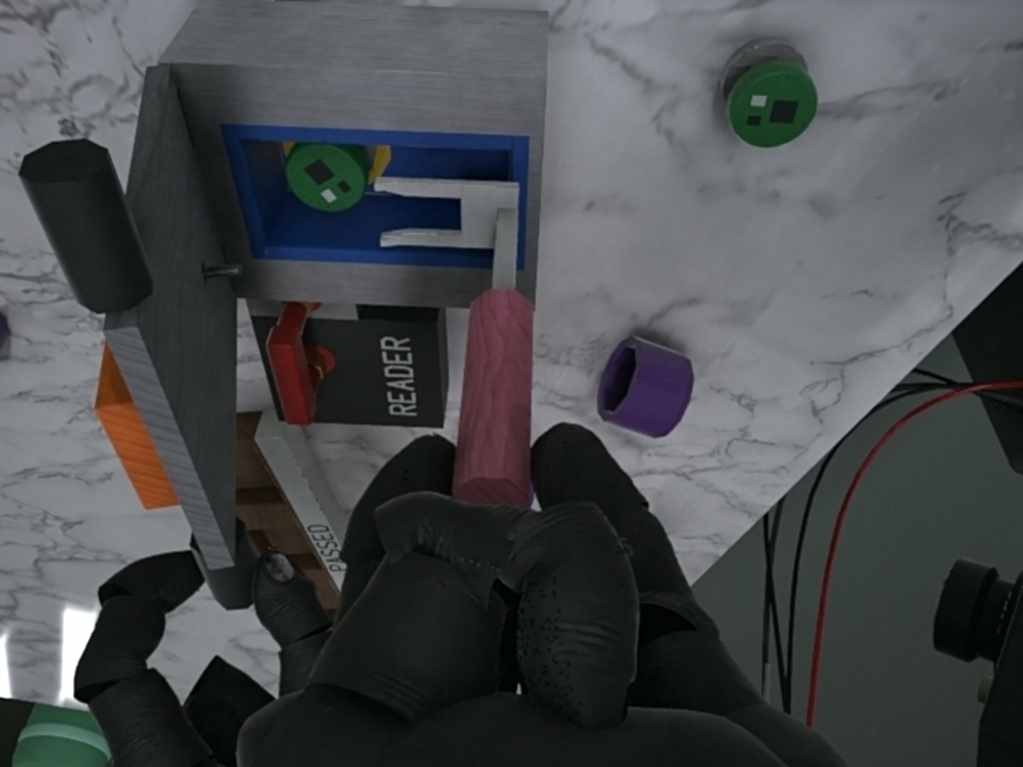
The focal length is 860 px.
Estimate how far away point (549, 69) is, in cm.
33.8
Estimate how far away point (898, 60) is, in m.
0.329
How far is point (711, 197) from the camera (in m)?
0.377
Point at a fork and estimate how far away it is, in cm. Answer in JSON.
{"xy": [506, 461], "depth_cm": 21.1}
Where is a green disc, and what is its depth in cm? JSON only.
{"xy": [786, 100], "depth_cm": 31.2}
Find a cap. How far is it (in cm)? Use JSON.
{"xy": [649, 394], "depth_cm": 41.1}
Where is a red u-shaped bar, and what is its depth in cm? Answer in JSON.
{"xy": [300, 405], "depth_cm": 37.9}
